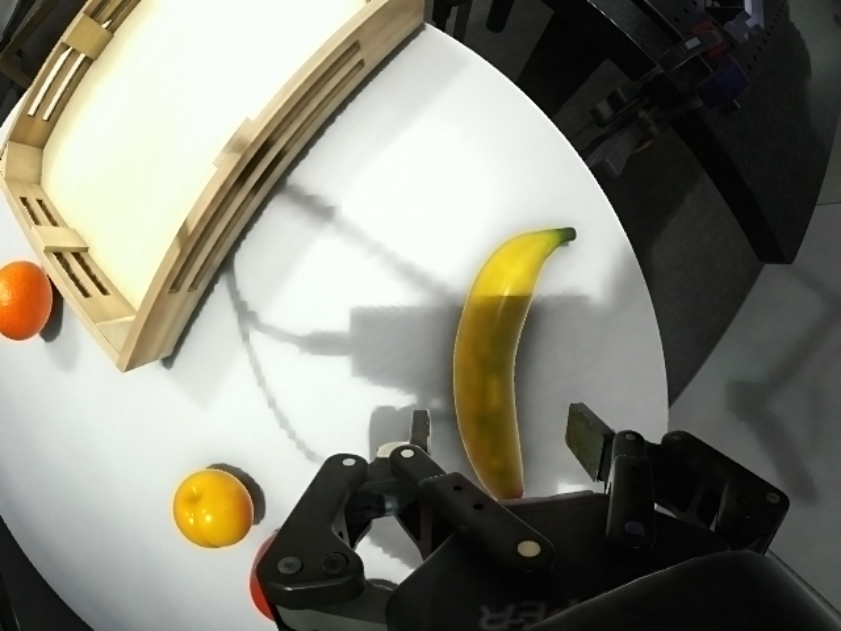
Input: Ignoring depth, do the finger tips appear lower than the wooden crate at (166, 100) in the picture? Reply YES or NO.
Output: YES.
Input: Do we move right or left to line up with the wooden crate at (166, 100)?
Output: Left, no doubt.
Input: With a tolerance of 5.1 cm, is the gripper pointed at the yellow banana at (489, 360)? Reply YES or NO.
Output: YES
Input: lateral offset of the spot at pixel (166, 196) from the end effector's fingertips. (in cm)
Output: 21.7 cm to the left, more or less.
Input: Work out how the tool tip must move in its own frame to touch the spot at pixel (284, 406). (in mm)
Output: Go 129 mm to the left, 22 mm down and 60 mm forward.
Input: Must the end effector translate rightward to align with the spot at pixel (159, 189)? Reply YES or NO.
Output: NO
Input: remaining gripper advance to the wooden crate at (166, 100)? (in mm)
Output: I'd say 61 mm.
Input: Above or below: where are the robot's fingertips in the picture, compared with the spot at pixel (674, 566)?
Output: The robot's fingertips appear above the spot at pixel (674, 566) in the picture.
